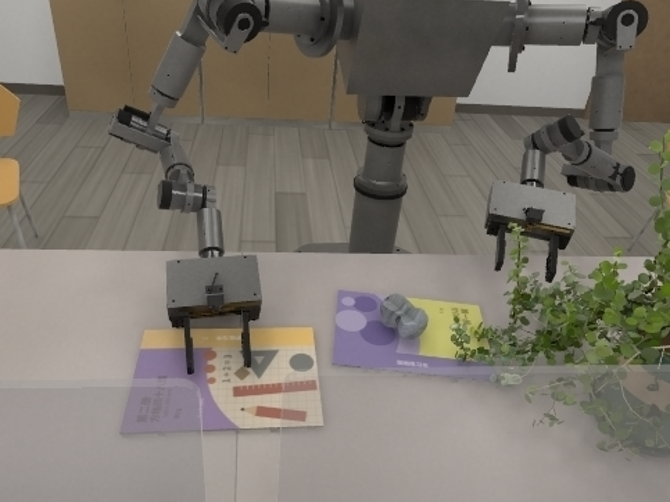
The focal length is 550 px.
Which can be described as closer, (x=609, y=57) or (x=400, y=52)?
(x=400, y=52)

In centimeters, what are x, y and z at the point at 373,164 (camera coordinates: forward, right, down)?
(138.5, 9.9, -22.1)

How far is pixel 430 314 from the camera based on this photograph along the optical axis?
3.155 feet

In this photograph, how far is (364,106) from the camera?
4.246 ft

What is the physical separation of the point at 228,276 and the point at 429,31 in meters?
0.634

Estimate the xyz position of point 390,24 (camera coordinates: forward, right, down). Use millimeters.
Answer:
(1047, 108, -442)

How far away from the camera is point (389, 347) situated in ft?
2.905

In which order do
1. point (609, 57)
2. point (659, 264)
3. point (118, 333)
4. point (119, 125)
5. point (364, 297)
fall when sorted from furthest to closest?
1. point (609, 57)
2. point (119, 125)
3. point (364, 297)
4. point (118, 333)
5. point (659, 264)

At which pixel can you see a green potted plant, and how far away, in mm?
[656, 315], 608 mm

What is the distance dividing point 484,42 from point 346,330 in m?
0.665

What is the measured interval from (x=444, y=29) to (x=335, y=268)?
0.523 m

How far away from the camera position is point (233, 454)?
2.331ft

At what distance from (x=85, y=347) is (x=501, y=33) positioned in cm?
100.2

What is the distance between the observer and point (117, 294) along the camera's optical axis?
3.076 feet

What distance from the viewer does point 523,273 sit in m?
1.096

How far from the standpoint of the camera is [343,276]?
3.399ft

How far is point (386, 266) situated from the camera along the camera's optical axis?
107.4 cm

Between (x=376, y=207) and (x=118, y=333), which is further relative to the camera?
(x=376, y=207)
